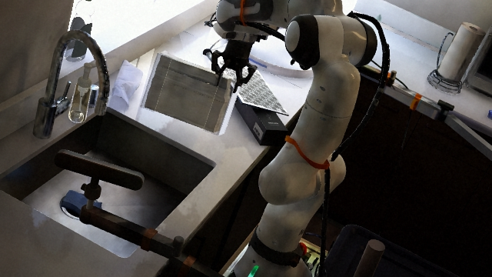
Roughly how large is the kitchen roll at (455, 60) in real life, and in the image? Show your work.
True span ≈ 27.8 cm
Endpoints: (444, 81), (475, 25)
Apparent span = √((475 − 444)² + (81 − 25)²) = 64 px
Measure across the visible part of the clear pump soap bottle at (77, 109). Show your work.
True span ≈ 11.1 cm
Endpoints: (75, 122), (83, 87)
Apparent span = √((83 − 75)² + (122 − 87)²) = 36 px
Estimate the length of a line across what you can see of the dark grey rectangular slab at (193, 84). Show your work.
True span ≈ 16.2 cm
Endpoints: (166, 75), (215, 92)
Apparent span = √((215 − 166)² + (92 − 75)²) = 52 px
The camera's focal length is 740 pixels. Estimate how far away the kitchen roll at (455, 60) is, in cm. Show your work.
Depth = focal length × true span / apparent span = 740 × 27.8 / 64 = 321.4 cm
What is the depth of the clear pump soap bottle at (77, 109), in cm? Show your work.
Depth = focal length × true span / apparent span = 740 × 11.1 / 36 = 228.2 cm
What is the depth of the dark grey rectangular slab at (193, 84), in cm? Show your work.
Depth = focal length × true span / apparent span = 740 × 16.2 / 52 = 230.5 cm
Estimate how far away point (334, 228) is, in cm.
371.0
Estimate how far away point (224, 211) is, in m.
2.41
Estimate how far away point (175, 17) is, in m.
2.84
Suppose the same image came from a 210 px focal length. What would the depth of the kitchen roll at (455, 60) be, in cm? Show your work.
Depth = focal length × true span / apparent span = 210 × 27.8 / 64 = 91.2 cm
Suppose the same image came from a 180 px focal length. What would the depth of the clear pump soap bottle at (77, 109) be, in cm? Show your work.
Depth = focal length × true span / apparent span = 180 × 11.1 / 36 = 55.5 cm
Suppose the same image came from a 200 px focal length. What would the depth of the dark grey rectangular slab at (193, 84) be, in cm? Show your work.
Depth = focal length × true span / apparent span = 200 × 16.2 / 52 = 62.3 cm
